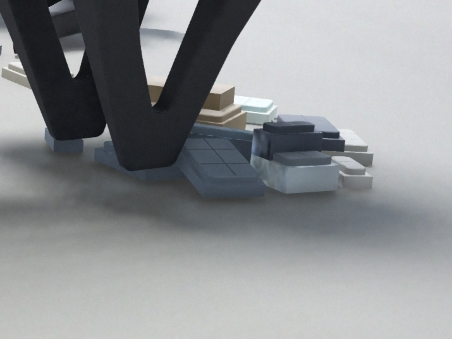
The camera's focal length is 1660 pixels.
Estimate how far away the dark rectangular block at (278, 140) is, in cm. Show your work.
Real size ≈ 1.8 cm
Endpoints: (252, 142), (322, 137)
Size in the image = √((322 − 252)² + (142 − 137)²) = 70 px
Depth = focal length × real size / size in the image = 1660 × 1.8 / 70 = 42.7 cm
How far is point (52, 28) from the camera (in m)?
0.41
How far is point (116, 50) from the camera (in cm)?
37.7
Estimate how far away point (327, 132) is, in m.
0.44
